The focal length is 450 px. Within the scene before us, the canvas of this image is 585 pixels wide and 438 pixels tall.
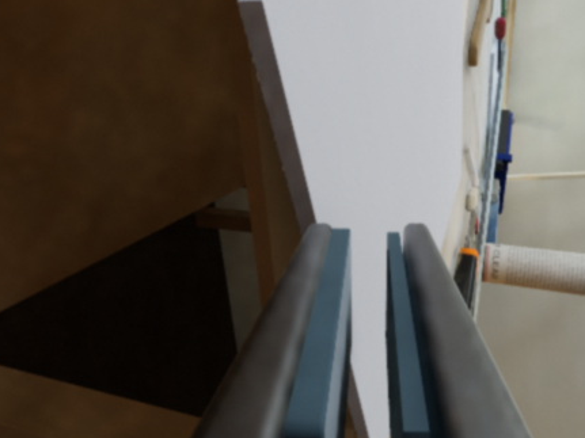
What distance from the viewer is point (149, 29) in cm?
94.0

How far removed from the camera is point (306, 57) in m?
0.082

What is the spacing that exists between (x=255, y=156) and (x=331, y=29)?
16.2cm

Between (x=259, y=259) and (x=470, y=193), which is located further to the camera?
(x=470, y=193)

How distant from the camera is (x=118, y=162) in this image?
91.0 centimetres

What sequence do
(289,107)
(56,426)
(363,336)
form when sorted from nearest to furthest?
1. (289,107)
2. (363,336)
3. (56,426)

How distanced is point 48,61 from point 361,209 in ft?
2.629

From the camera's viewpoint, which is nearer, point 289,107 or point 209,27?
point 289,107

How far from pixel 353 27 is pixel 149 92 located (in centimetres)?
92.8

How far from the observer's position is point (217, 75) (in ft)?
3.716

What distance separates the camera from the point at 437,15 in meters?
0.177

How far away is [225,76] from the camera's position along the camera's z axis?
116.1cm

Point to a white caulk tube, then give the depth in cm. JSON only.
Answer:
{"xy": [544, 273], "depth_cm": 55.3}

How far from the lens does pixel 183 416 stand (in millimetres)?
444

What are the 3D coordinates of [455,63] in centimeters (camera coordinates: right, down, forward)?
(8.8, -8.4, 22.8)

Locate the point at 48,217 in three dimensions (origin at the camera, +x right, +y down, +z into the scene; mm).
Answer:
(-380, -3, 803)

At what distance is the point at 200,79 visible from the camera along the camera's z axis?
3.543 ft

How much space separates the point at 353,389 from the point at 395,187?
0.064 metres
